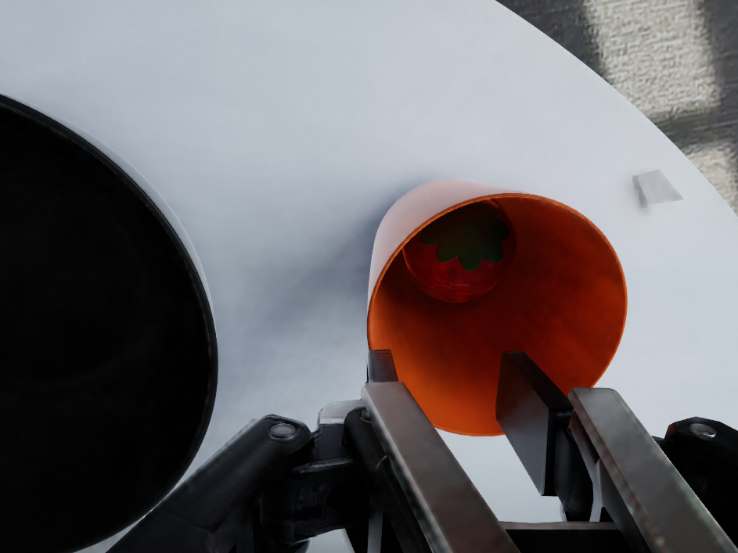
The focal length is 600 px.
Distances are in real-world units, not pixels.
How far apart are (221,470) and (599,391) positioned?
72 mm

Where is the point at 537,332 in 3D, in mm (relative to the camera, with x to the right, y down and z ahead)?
(62, 21, 221)

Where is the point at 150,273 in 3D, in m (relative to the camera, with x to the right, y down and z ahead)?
(-0.090, -0.001, 0.243)

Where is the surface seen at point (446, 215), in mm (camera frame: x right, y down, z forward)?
(28, -22, 213)

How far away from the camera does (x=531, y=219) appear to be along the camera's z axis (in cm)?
22.2

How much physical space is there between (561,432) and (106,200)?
18.8 cm

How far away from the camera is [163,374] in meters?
0.247

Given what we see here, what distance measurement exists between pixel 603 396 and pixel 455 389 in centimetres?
10.0

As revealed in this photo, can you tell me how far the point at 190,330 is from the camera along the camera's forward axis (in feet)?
0.776

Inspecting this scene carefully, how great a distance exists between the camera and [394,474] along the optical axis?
94mm

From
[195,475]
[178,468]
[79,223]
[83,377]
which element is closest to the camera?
[195,475]

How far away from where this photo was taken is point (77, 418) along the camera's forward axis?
0.836ft

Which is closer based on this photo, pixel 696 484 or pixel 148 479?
pixel 696 484

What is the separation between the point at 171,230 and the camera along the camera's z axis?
0.578ft

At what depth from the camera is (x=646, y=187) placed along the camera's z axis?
254 millimetres

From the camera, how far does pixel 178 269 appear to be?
23.3 cm

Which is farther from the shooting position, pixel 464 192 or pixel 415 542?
pixel 464 192

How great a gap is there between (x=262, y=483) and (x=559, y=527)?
4.9cm

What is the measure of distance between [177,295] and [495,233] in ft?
0.419

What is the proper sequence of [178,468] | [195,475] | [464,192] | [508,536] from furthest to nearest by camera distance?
[178,468]
[464,192]
[195,475]
[508,536]

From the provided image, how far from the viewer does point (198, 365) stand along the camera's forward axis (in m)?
0.228

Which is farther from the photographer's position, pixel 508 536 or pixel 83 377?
pixel 83 377

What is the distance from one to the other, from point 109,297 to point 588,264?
18.8 centimetres
